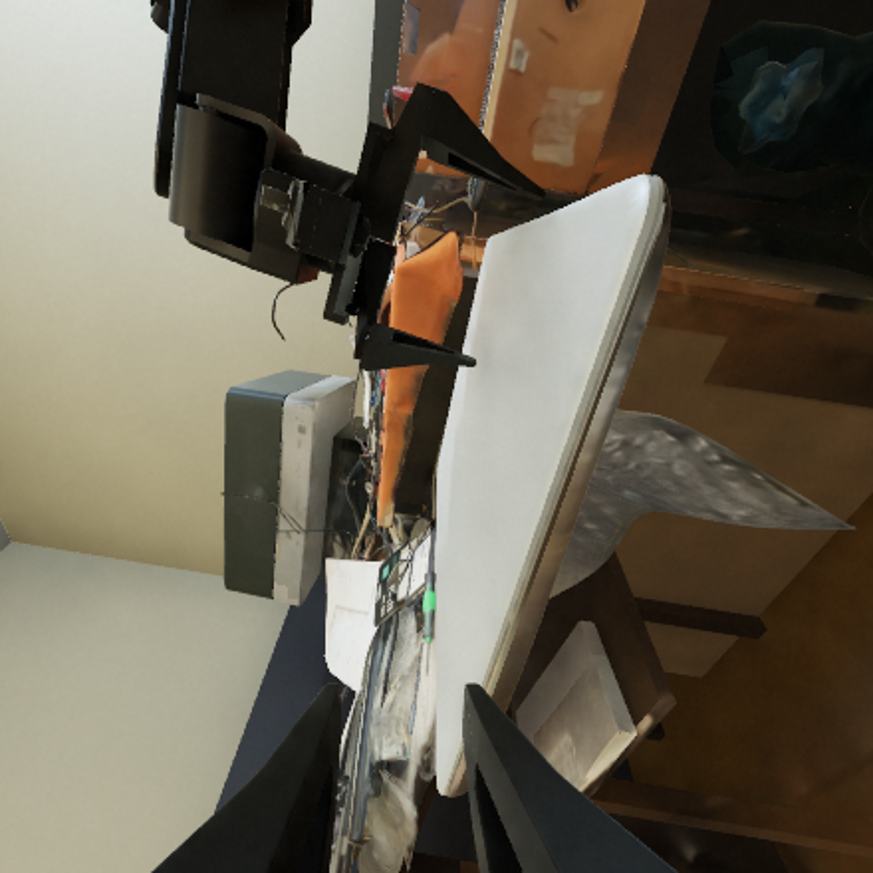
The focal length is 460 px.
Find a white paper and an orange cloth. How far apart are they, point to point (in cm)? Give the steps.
White paper: at (348, 586), depth ≈ 87.4 cm
Orange cloth: at (435, 286), depth ≈ 52.1 cm
Gap across the image ≈ 44.8 cm
Depth gap = 87.4 - 52.1 = 35.3 cm
Straight-line distance = sqrt(gap across the image^2 + depth gap^2) = sqrt(44.8^2 + 35.3^2) = 57.0 cm
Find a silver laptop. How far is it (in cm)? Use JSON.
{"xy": [538, 457], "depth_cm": 14.8}
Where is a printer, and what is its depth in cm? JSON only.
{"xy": [304, 409], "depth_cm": 85.8}
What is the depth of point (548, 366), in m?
0.156
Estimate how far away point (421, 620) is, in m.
0.590
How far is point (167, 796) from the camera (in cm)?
145.3
